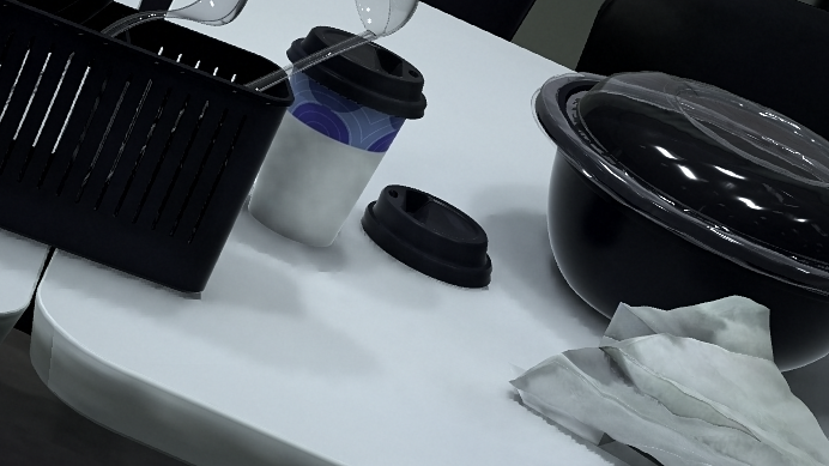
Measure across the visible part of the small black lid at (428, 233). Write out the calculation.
True size ~ 7.9 cm
Endpoints: (369, 204), (492, 266)
Apparent size = sqrt((492 - 369)**2 + (266 - 204)**2) = 138 px
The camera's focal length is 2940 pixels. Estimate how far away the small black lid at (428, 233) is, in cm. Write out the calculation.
Depth = focal length * true size / apparent size = 2940 * 7.9 / 138 = 168.3 cm
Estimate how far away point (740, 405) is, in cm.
157.0
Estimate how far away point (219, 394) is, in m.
1.36
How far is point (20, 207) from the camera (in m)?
1.43
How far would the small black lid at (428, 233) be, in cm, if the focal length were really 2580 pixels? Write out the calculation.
Depth = focal length * true size / apparent size = 2580 * 7.9 / 138 = 147.7 cm
